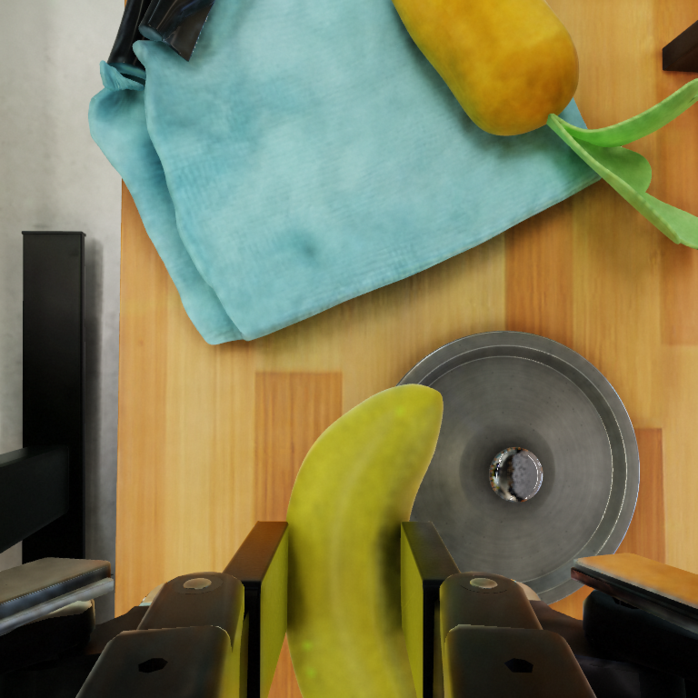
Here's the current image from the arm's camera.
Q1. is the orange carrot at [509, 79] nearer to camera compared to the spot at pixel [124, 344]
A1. yes

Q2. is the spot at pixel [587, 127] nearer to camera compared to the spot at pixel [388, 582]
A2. no

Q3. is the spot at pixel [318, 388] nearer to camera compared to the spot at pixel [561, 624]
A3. no

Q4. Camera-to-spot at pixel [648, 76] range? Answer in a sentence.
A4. The camera sees the spot at pixel [648, 76] at a depth of 21.4 cm.

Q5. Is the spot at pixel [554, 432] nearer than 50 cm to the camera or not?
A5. yes

